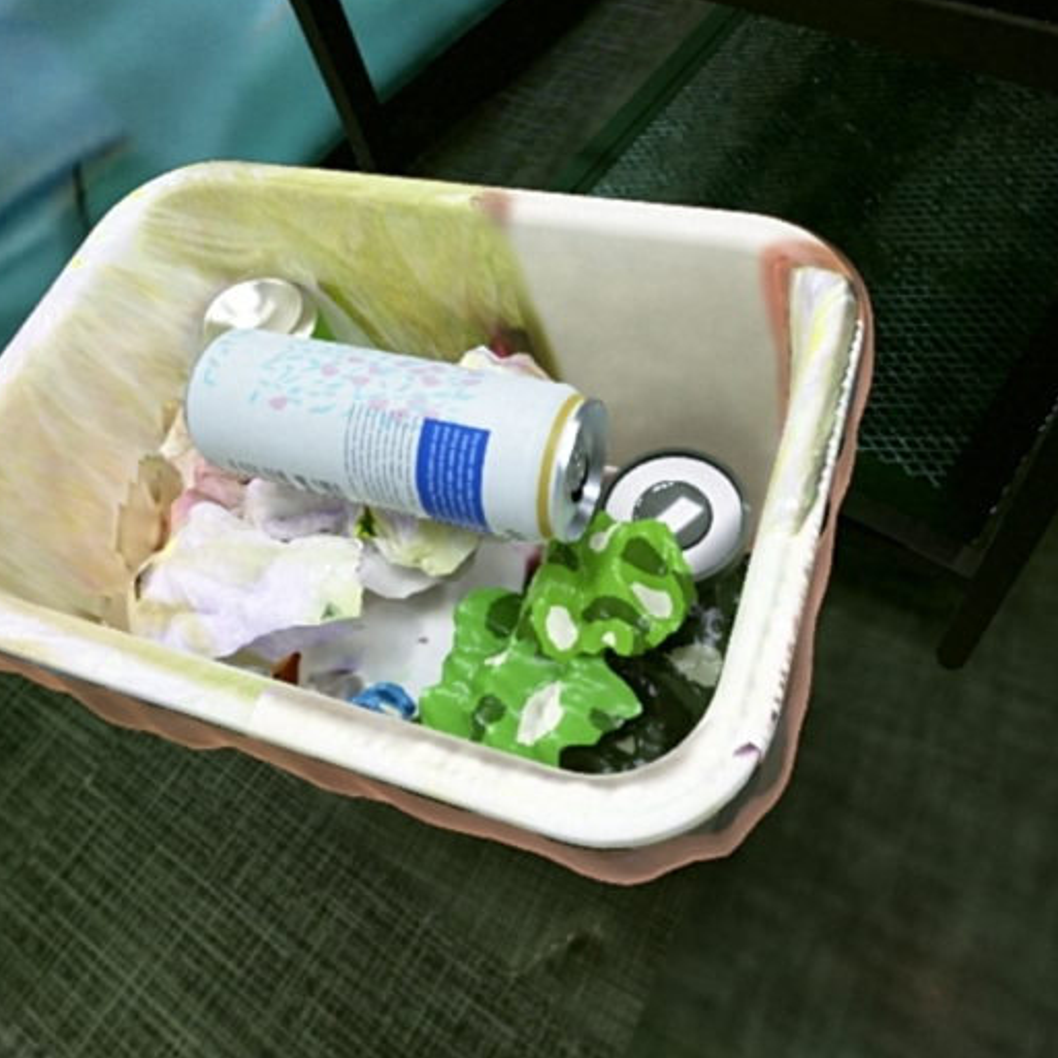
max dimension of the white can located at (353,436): 15.7 cm.
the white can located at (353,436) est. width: 5.5 cm.
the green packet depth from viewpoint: 34.9 cm.
